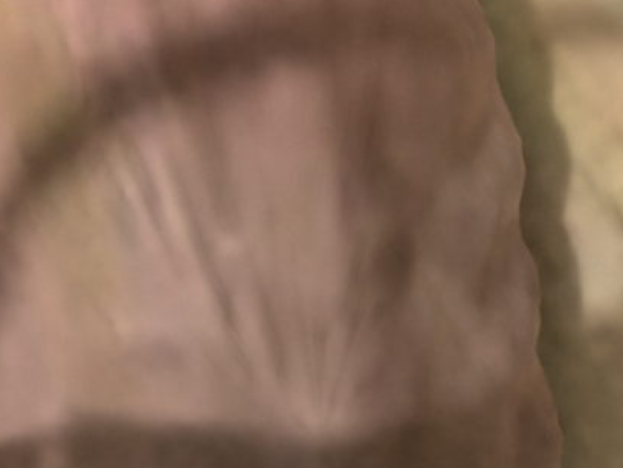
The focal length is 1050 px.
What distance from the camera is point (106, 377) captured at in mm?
110

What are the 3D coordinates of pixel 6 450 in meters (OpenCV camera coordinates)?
(-0.034, 0.024, 0.116)

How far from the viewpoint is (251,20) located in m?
0.10

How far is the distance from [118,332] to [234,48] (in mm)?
32

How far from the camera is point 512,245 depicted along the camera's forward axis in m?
0.14

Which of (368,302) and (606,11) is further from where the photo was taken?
(606,11)

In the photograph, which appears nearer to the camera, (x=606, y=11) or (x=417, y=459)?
(x=417, y=459)

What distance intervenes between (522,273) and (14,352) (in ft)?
0.21

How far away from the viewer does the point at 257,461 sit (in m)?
0.11

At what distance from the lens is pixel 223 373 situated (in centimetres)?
10.8

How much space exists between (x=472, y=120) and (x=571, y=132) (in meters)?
0.04

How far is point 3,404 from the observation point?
11.5 cm

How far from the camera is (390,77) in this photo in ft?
0.38

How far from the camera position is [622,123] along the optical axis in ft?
0.53

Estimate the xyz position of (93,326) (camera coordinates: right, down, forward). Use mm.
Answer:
(-23, 10, 109)

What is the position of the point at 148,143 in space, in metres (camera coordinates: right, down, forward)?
(-0.016, -0.009, 0.105)

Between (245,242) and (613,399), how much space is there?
0.08 m

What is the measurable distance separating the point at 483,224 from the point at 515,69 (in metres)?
0.04

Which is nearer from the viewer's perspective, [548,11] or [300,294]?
[300,294]

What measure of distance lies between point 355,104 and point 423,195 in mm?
15

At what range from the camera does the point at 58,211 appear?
107 mm
